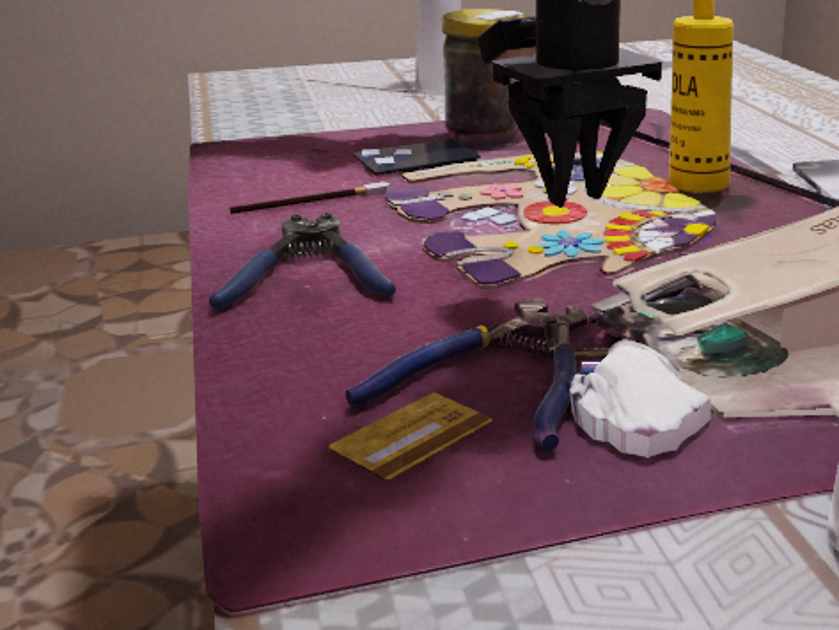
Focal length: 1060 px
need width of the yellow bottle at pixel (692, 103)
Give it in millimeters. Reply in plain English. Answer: Close to 59 mm.
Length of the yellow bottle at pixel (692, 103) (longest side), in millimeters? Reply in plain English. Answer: It comes to about 167 mm.
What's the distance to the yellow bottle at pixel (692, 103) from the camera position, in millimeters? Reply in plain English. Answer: It's 1016 mm away.
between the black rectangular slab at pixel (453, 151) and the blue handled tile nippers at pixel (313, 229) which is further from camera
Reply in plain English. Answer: Looks like the black rectangular slab.
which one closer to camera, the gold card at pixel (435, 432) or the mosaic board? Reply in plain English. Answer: Closer: the gold card
